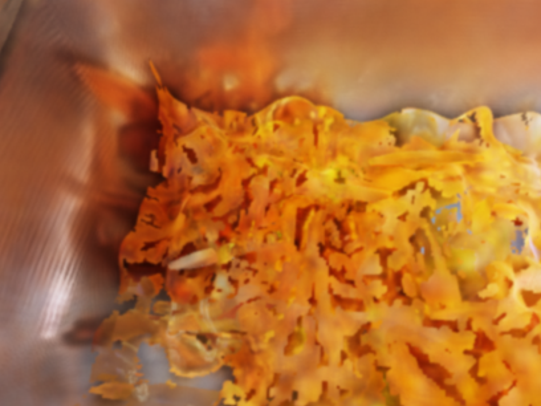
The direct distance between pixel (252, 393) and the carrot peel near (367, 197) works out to 13.6 cm.
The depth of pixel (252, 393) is 23.6 cm.
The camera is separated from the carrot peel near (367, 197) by 27.3 cm.
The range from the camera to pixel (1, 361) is 17.3 cm.
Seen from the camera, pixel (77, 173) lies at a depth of 22.8 cm.
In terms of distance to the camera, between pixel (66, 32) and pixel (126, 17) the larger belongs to pixel (126, 17).
